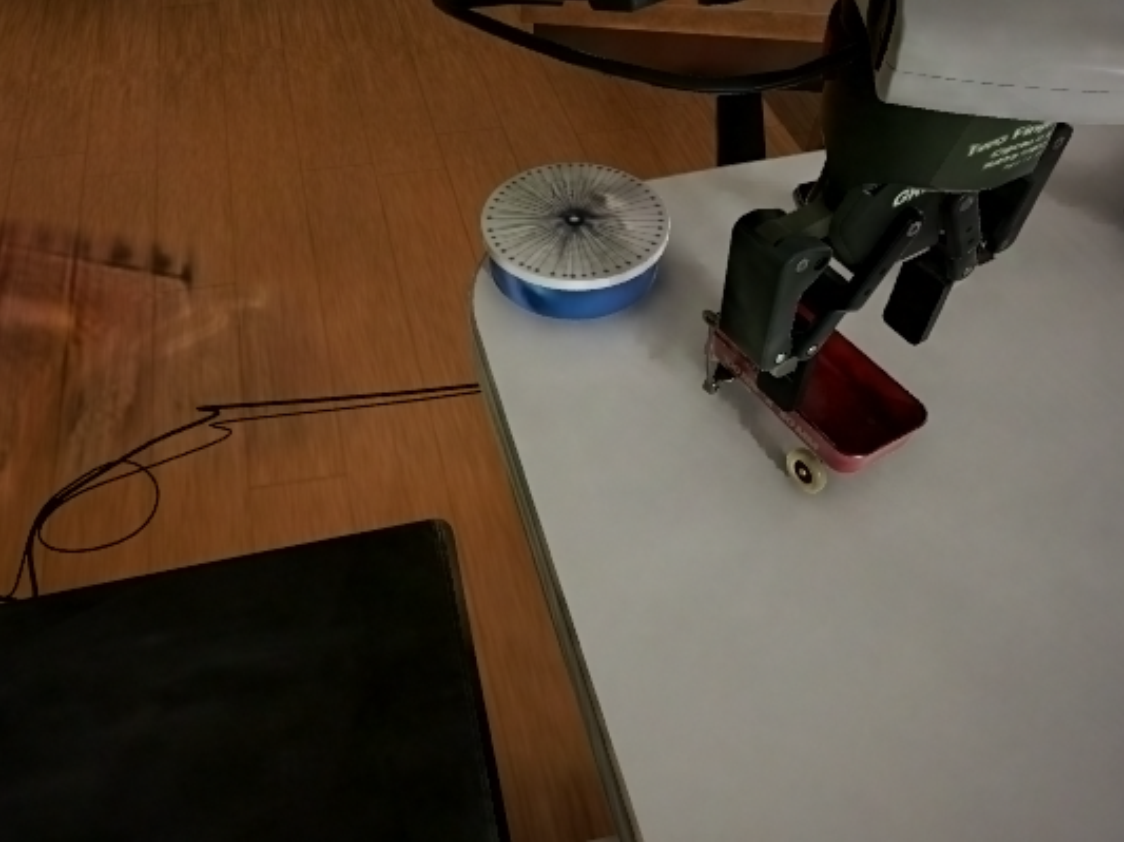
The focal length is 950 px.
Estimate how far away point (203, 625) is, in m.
0.641
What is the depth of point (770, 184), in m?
0.587
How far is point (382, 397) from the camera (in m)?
1.434
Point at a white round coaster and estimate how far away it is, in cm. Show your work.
Position in the image: (610, 214)
Edges: (480, 226), (670, 226)
Apparent size = 670 − 480 = 190 px
True size ≈ 10.2 cm
Depth = focal length × true size ÷ apparent size = 950 × 10.2 ÷ 190 = 51.0 cm
